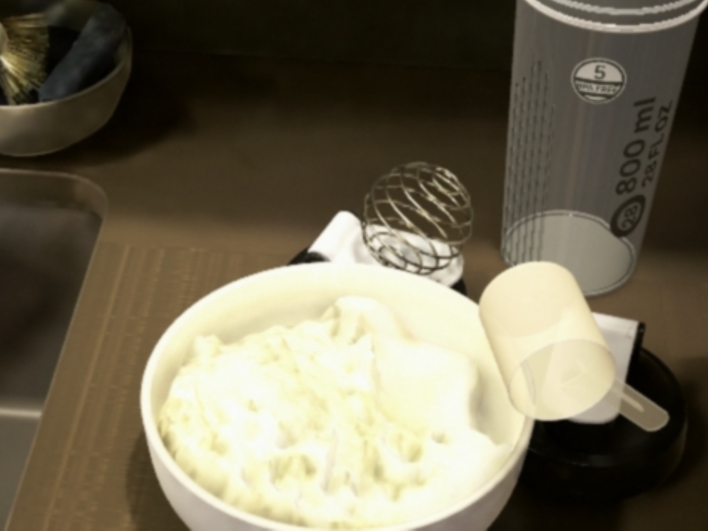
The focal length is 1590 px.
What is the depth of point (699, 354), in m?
0.79
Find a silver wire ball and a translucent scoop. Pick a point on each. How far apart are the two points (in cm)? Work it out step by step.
Silver wire ball: at (424, 168), depth: about 75.9 cm
Translucent scoop: at (512, 319), depth: about 64.7 cm
Gap in the image plane: about 7.2 cm
Depth gap = 75.9 - 64.7 = 11.2 cm
Distance = sqrt(gap in the image plane^2 + depth gap^2) = sqrt(7.2^2 + 11.2^2) = 13.3 cm
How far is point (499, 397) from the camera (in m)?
0.70
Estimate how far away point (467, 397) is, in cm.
70.7
